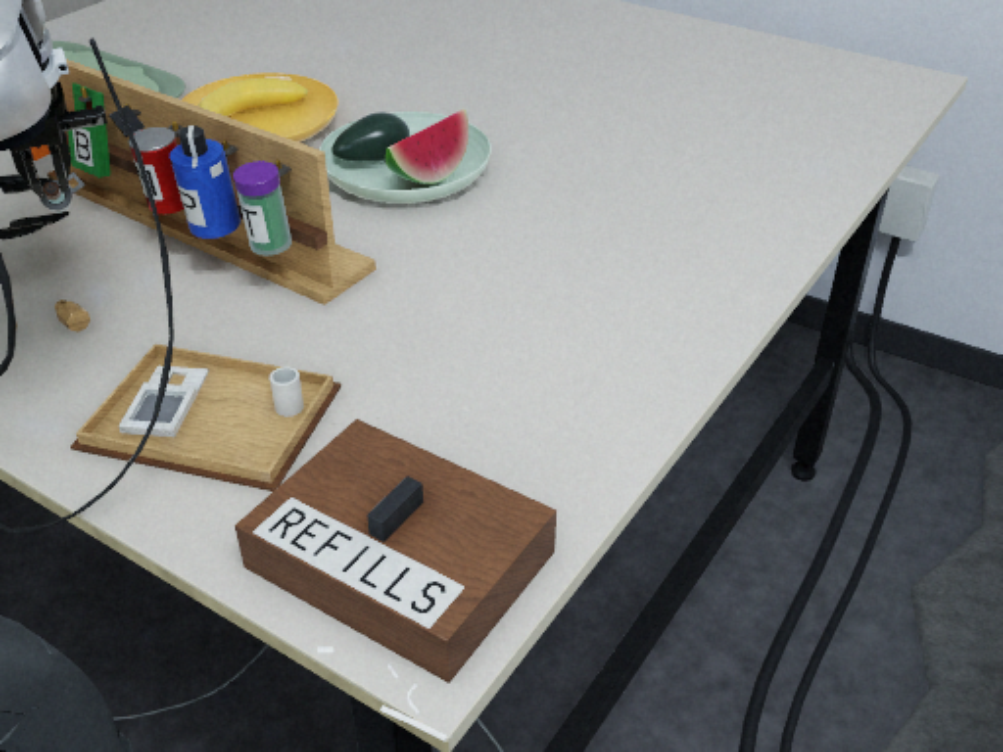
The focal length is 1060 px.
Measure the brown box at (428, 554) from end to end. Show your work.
Actual size ≈ 18.6 cm
Opposite edges: (290, 476), (513, 602)
Size in the image = √((513 - 290)² + (602 - 476)²) = 256 px
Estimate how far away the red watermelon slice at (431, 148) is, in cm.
117.8
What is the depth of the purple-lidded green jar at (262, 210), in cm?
93.6
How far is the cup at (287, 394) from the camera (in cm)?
88.7
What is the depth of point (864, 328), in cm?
214.7
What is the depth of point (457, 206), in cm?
116.4
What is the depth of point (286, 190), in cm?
98.1
